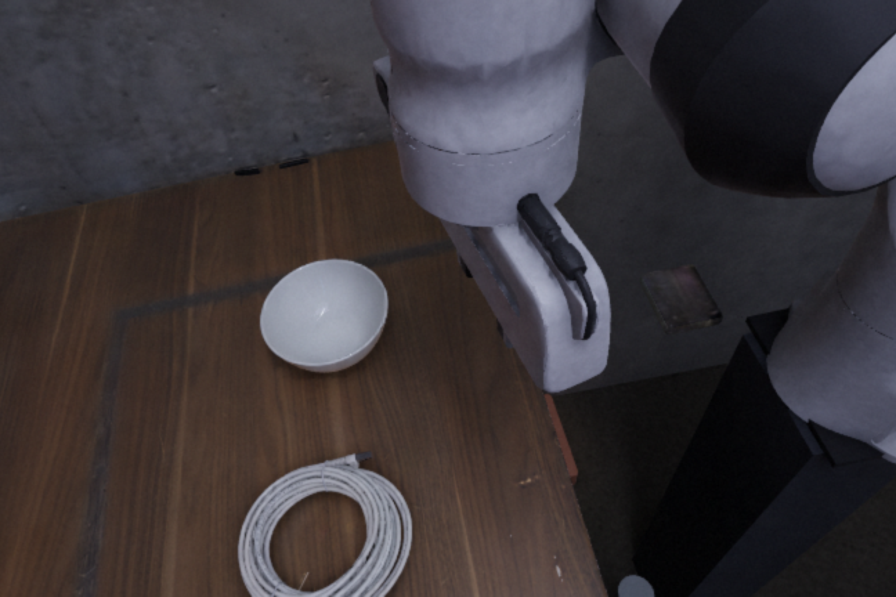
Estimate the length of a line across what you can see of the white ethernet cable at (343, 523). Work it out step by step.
Actual size ≈ 16.1 cm
Edge pixels: (243, 523), (412, 523)
Size in pixels = 412 - 243 = 169 px
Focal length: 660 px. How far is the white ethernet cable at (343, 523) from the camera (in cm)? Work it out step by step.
Depth = focal length * actual size / size in pixels = 660 * 16.1 / 169 = 62.9 cm
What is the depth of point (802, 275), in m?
1.381
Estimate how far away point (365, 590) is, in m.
0.585
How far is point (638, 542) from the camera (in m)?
1.409
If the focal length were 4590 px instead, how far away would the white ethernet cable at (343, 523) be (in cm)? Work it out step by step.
Depth = focal length * actual size / size in pixels = 4590 * 16.1 / 169 = 437.3 cm
